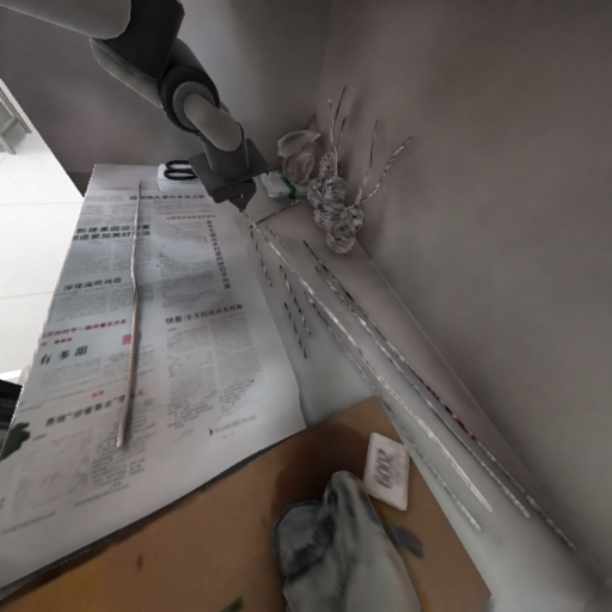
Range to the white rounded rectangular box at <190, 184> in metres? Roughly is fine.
0.47 m
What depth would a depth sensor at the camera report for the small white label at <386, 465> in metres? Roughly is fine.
0.23 m
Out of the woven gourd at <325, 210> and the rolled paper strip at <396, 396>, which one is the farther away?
the woven gourd
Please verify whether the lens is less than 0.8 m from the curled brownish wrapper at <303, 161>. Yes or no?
yes
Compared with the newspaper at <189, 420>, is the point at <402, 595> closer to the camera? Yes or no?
yes
